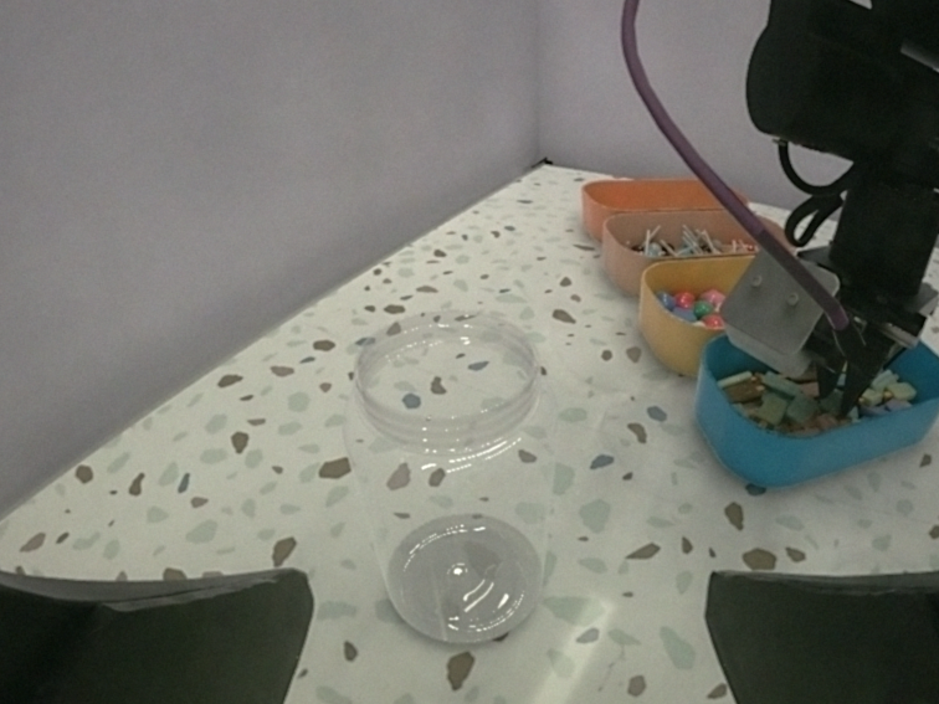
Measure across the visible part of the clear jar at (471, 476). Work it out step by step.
Physical size: about 6.3 cm
Endpoints: (352, 476), (553, 476)
Size in pixels = 553 - 352 = 201 px
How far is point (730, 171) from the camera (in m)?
0.725
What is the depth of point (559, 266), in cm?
50.6
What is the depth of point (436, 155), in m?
0.623
